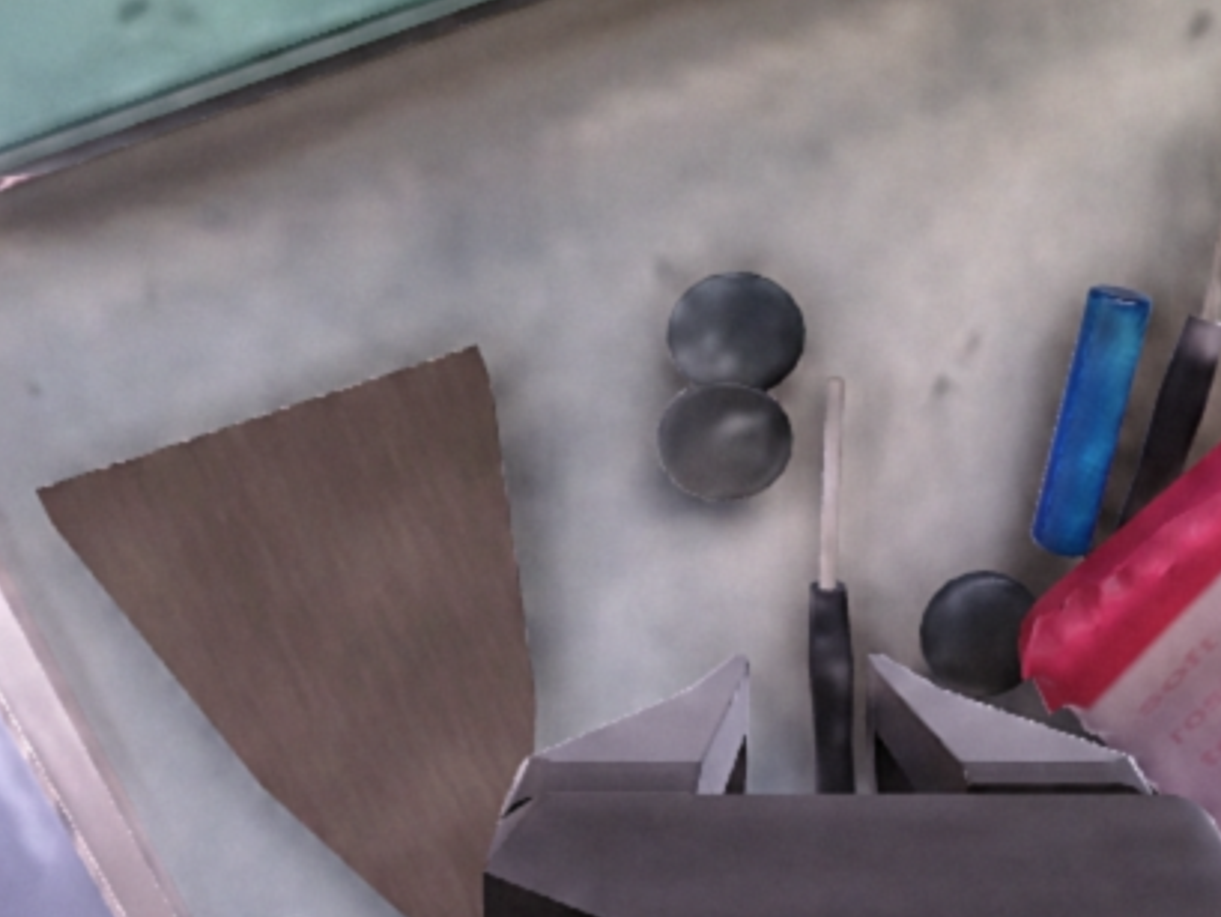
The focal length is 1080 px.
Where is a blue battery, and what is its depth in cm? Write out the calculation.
Position in the image: (1082, 470)
Endpoints: (1056, 552), (1122, 286)
Size in the image = sqrt((1122 - 1056)^2 + (552 - 286)^2) = 274 px
Actual size: about 4.3 cm
Depth = focal length * actual size / size in the image = 1080 * 4.3 / 274 = 16.9 cm
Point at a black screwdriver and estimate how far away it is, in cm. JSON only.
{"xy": [822, 634], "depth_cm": 18.0}
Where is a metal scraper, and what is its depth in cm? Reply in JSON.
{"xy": [338, 589], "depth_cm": 17.6}
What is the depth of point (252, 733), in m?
0.182
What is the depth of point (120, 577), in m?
0.176
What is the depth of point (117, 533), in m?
0.174
